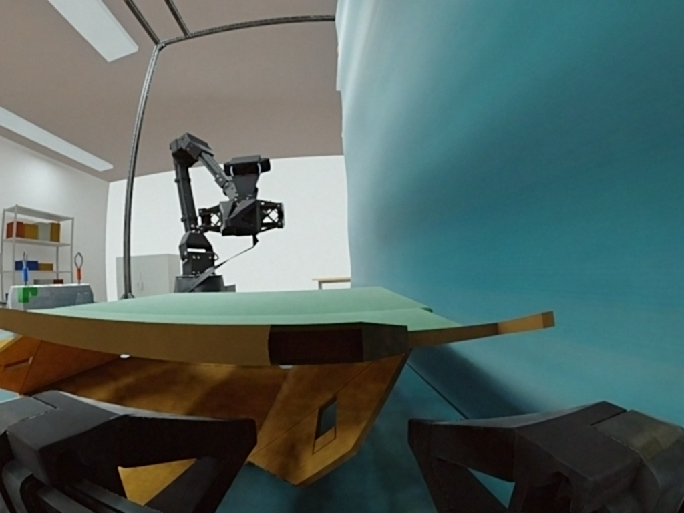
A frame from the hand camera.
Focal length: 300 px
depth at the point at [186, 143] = 633 millimeters
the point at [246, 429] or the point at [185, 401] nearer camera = The point at [246, 429]
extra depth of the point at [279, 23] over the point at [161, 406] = 661 millimeters
